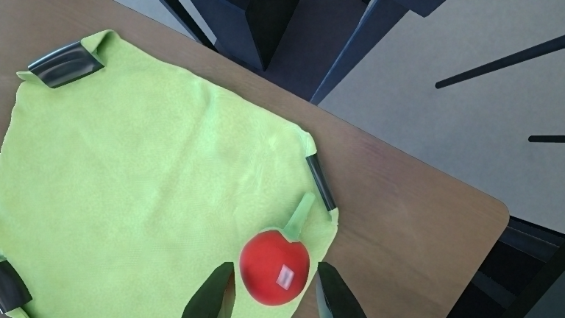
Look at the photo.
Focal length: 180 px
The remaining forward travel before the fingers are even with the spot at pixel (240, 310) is 4.2 centimeters.
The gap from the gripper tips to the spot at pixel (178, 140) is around 13.4 centimeters.
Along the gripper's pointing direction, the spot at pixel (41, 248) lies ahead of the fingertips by 4.6 centimeters.
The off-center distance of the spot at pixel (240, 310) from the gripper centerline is 3.6 centimeters left.
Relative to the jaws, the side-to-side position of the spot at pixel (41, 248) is 22.2 centimeters left.
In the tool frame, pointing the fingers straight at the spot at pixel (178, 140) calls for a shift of 8.6 centimeters left and 9.3 centimeters up.
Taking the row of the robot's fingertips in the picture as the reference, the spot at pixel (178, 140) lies above it.
